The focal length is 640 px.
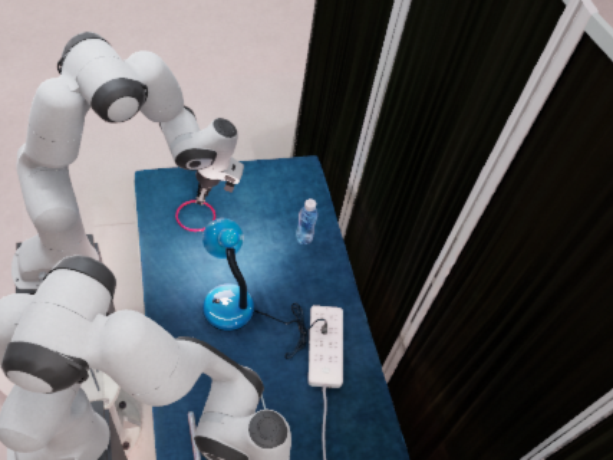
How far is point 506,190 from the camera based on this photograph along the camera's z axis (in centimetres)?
134.6

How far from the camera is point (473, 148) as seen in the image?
1.451m

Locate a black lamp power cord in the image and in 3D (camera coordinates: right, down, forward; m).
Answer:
(297, 348), at (-0.023, 0.320, 1.725)

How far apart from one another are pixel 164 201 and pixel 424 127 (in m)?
0.822

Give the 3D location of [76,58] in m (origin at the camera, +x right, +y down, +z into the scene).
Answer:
(-0.471, -0.352, 1.321)

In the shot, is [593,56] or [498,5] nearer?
[593,56]

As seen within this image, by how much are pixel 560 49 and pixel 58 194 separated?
1084 millimetres

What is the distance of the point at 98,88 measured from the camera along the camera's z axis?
1.283 meters

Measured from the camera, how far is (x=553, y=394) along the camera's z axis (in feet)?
4.446

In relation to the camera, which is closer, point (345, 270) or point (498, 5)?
point (498, 5)

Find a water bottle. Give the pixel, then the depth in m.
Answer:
(309,219), 1.825 m

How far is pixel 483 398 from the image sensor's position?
5.389ft

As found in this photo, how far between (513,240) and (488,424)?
55.9 cm

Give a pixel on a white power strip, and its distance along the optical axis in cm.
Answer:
(326, 364), 168.2 cm

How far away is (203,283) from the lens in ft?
5.951

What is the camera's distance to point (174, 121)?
169.8 cm

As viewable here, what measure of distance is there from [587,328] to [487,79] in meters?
0.548

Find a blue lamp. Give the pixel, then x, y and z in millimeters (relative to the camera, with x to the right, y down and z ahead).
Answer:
(227,233), at (-196, 9, 1592)

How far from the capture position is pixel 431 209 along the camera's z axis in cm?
170.3

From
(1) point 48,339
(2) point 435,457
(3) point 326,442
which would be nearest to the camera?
(1) point 48,339

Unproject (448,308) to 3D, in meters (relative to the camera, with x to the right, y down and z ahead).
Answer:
(0.381, 0.210, 1.703)
